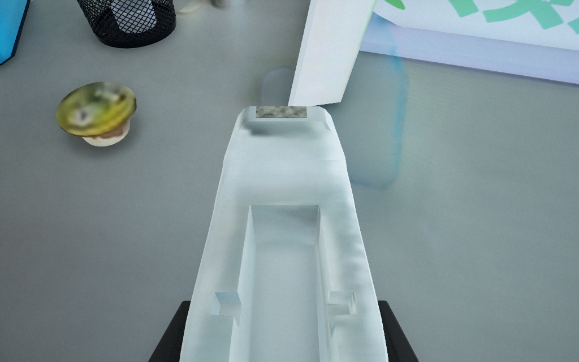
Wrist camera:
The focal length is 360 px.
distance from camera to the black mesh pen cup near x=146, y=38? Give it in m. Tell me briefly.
0.312 m.
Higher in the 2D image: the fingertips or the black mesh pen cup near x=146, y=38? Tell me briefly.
In the 2D image, the black mesh pen cup near x=146, y=38 appears higher than the fingertips.
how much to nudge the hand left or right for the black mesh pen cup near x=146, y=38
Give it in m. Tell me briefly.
0.121 m to the left, approximately.
